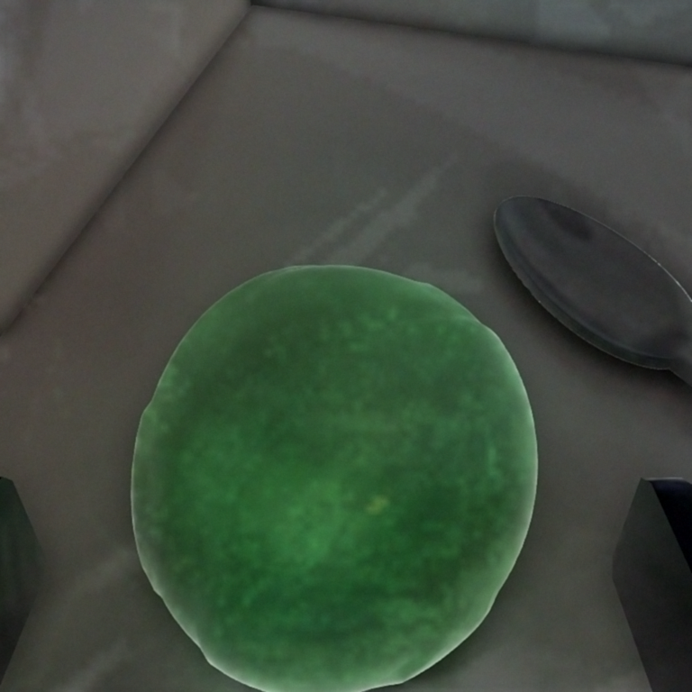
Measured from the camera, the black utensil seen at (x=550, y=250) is 190 mm away.
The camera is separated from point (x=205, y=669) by 127 mm.
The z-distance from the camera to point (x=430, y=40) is 265 mm.
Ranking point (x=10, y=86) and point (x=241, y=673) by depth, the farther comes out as point (x=10, y=86).
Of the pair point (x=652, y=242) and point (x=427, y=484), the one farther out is point (x=652, y=242).
